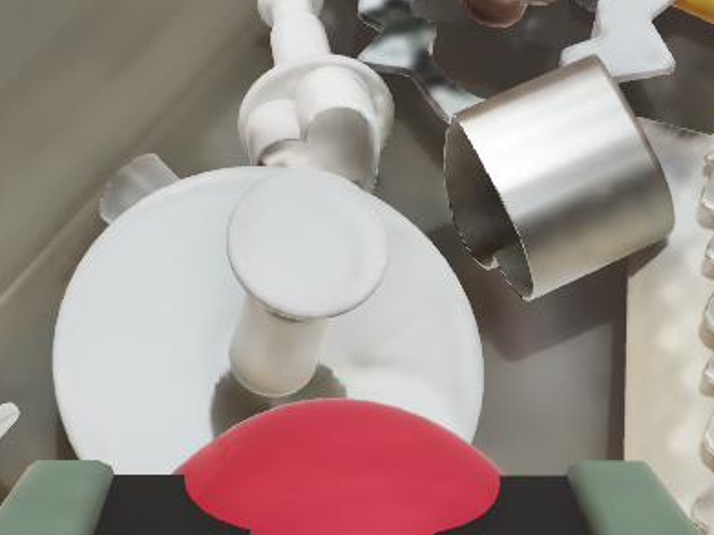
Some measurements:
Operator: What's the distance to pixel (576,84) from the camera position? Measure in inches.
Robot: 8.1 in
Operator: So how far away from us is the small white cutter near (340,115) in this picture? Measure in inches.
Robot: 8.5 in
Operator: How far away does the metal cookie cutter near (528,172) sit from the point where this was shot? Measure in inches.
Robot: 7.9 in
